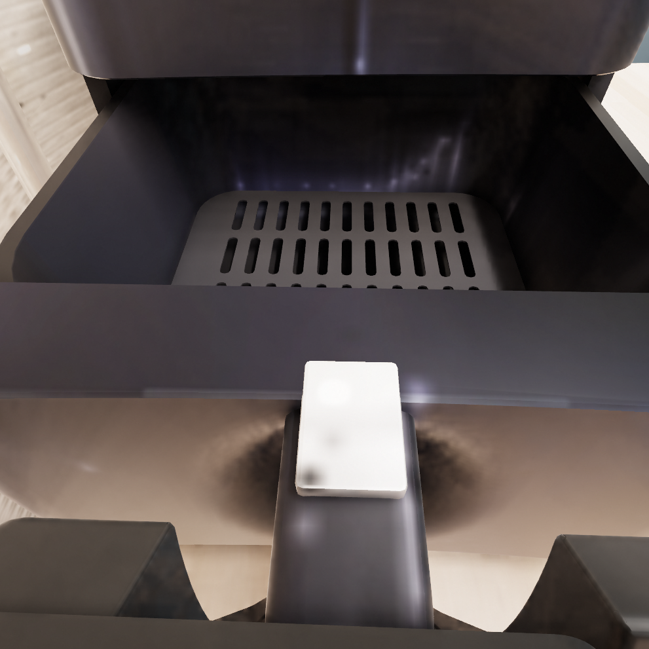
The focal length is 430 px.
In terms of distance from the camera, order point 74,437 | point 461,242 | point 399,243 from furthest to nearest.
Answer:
point 461,242 > point 399,243 > point 74,437

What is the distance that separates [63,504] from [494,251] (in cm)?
27.4

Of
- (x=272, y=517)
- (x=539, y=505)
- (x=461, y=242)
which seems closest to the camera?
(x=539, y=505)

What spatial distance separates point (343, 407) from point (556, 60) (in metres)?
0.203

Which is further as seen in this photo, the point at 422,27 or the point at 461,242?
the point at 461,242

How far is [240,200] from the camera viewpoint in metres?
0.329

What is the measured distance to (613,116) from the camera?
1.813 ft

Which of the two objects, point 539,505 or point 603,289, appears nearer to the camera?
point 539,505

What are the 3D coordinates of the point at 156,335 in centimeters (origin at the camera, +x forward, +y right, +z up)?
(11.1, -4.4, -0.3)

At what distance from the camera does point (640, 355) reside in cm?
10.4

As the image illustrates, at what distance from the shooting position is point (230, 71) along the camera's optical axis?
0.672ft

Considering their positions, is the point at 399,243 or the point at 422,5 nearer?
the point at 422,5

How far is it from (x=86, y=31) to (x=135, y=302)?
0.156 metres

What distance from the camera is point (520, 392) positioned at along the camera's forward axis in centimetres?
9.9

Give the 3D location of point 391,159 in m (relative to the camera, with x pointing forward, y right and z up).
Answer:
(0.318, 0.050, 0.123)

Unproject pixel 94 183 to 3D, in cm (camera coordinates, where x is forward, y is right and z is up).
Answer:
(20.9, -11.2, 6.9)

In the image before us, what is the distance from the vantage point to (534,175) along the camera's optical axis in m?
0.275

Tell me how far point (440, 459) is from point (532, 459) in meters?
0.033

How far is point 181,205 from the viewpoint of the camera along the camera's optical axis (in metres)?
0.303

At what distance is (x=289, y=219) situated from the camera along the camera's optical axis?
313 millimetres

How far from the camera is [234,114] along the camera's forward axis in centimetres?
30.0

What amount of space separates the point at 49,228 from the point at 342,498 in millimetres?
167

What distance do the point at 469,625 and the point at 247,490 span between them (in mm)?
91
